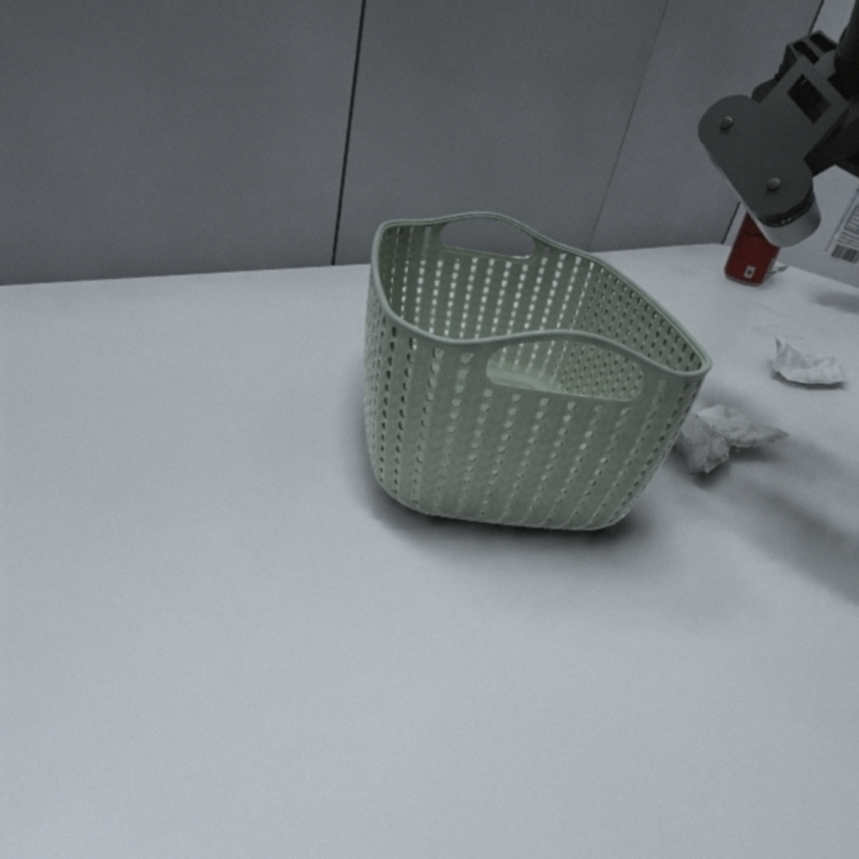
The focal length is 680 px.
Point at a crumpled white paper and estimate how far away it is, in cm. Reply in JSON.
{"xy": [702, 430], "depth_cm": 40.4}
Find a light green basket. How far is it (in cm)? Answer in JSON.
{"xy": [615, 385], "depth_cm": 38.5}
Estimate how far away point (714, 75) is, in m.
0.89
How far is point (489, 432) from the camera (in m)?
0.27
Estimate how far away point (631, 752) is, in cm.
22.1
